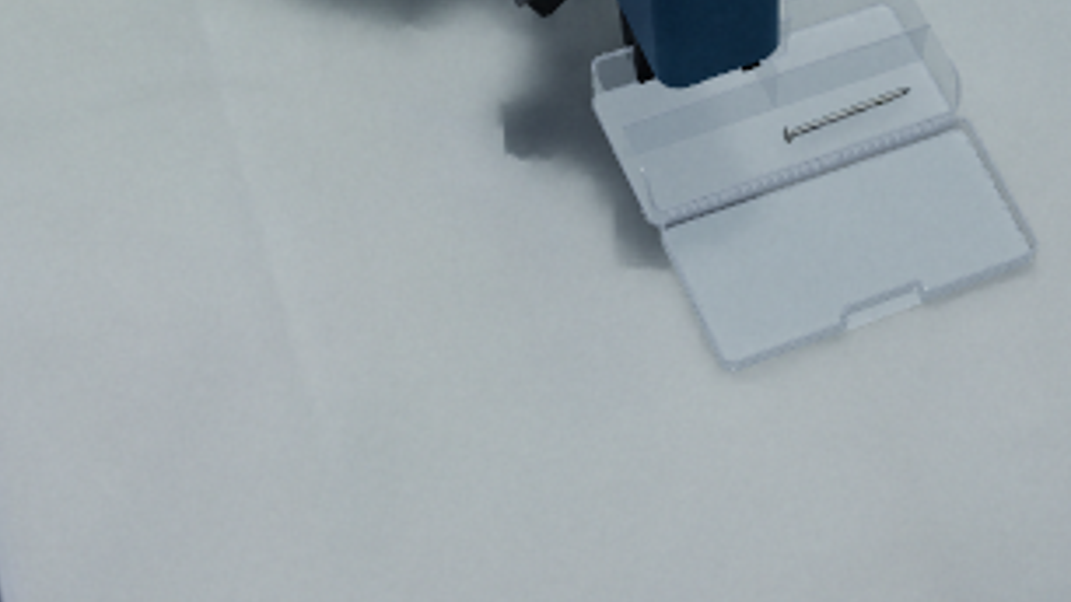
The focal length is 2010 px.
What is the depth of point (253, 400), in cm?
73.5
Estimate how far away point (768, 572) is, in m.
0.717
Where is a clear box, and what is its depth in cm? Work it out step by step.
Pixel: (827, 250)
Endpoints: (647, 222), (958, 105)
Size in the image = √((958 − 647)² + (222 − 105)²) = 332 px
Actual size ≈ 13.5 cm
Distance = focal length × actual size ÷ size in the image = 2010 × 13.5 ÷ 332 = 81.7 cm
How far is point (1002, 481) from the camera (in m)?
0.741
